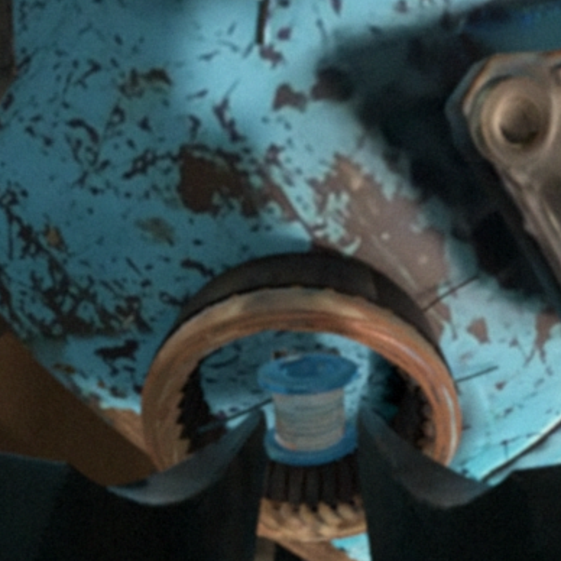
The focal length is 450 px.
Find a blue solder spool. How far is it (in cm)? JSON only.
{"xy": [317, 411], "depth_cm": 12.9}
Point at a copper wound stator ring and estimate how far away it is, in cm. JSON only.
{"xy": [425, 412], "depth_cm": 13.6}
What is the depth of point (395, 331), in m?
0.12
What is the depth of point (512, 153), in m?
0.07
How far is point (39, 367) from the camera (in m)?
0.55
